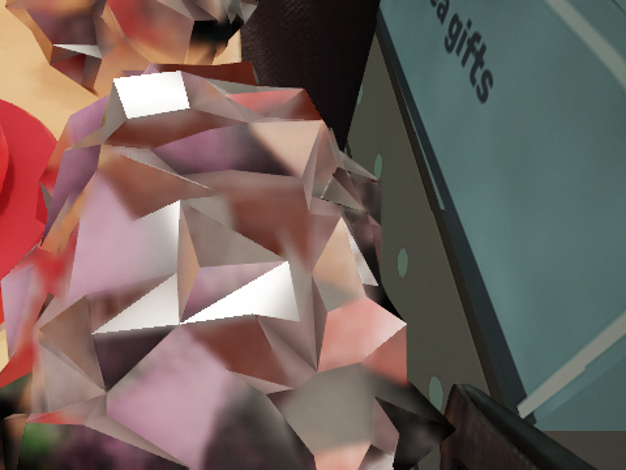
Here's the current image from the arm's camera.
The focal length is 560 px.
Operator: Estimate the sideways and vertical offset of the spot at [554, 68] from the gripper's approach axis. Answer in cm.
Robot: right: 12.0; up: 3.1
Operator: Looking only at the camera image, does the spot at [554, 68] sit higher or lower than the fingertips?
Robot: higher
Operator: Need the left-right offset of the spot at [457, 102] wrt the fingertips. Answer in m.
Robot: right: 0.114
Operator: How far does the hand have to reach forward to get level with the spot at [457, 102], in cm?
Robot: 22.0
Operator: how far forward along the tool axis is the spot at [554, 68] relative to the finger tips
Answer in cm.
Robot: 14.6
